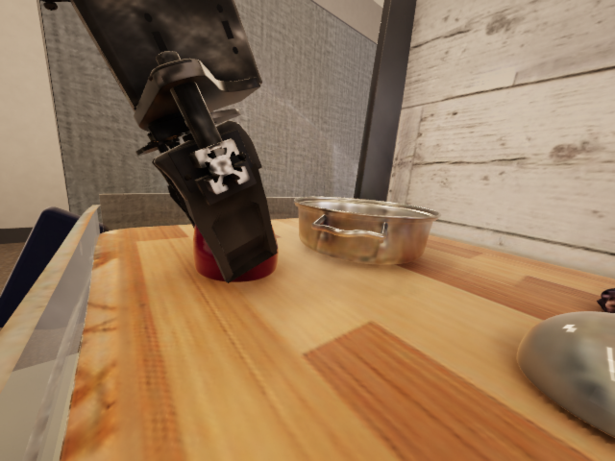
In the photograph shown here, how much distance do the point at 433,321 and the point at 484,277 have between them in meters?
0.07

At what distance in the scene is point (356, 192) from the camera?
0.792 feet

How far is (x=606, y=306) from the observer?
97mm

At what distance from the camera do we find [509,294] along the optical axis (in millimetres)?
112

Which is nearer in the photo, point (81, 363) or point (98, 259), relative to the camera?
point (81, 363)

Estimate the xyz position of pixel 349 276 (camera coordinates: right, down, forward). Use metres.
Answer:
(0.021, 0.023, 0.119)

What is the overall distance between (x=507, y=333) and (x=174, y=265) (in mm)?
139

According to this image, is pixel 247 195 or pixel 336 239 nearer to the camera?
pixel 247 195

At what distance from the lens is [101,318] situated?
0.241 ft

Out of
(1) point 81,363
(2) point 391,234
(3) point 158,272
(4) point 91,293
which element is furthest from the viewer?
(2) point 391,234

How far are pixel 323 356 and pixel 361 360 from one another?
10 millimetres

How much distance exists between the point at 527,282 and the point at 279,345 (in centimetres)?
13.9

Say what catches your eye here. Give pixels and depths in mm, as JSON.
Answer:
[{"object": "metal pot", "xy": [369, 224], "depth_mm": 126}]

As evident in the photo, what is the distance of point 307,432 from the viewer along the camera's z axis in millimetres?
45

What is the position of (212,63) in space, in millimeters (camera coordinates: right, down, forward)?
(-33, -59, 84)

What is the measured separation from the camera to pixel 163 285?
0.10 metres

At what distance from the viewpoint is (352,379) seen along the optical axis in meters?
0.06

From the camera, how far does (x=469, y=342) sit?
2.95 inches
